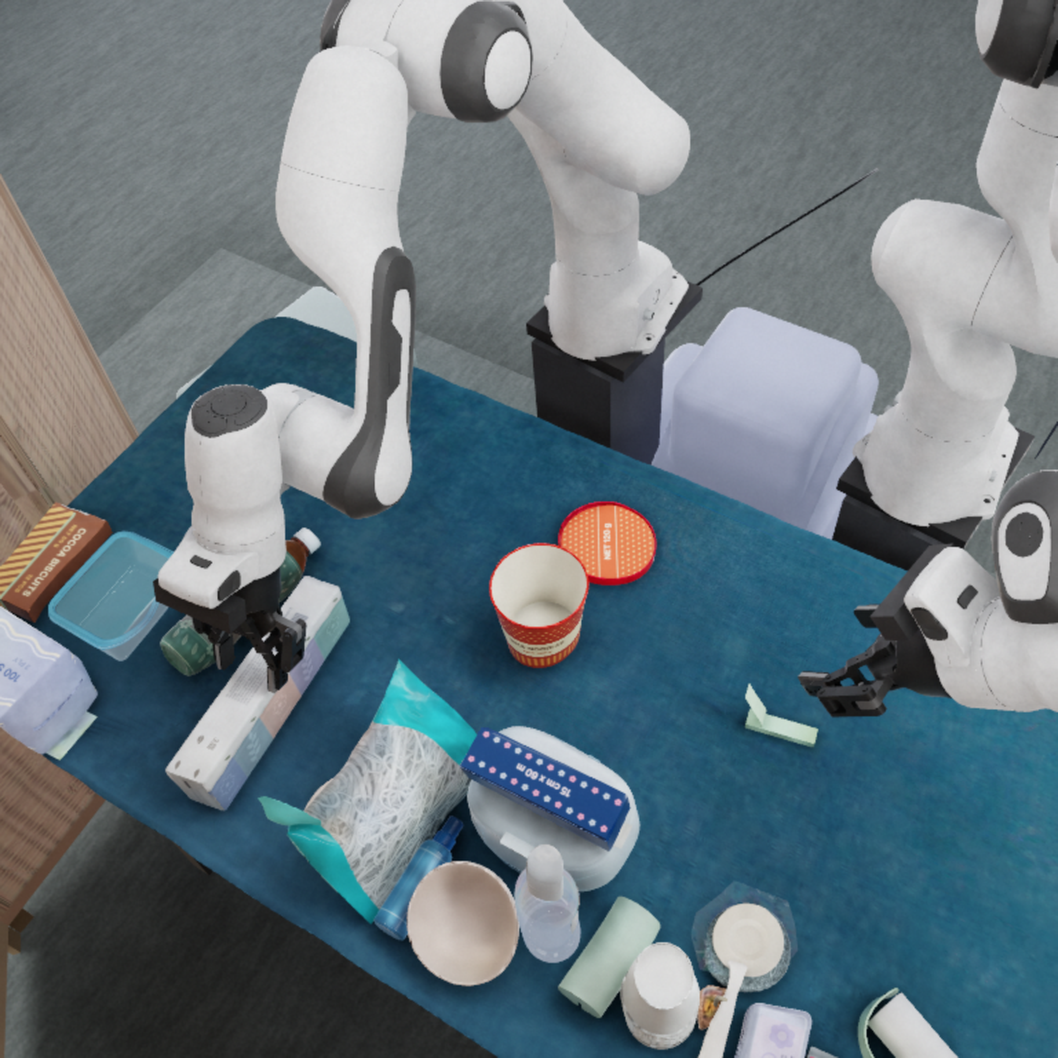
From this photo, how wide is the red instant noodle bucket at [539, 633]? Reply in plain English.
Looks like 10.7 cm.
Would you mind estimating how wide the dark blue box at [593, 799] is? Reply in plain English.
Roughly 5.3 cm.
What is the Euclidean distance between the red instant noodle bucket at [539, 633] and the clear plastic bag at [393, 765]? Reply in plain English.
Looks like 21.3 cm.
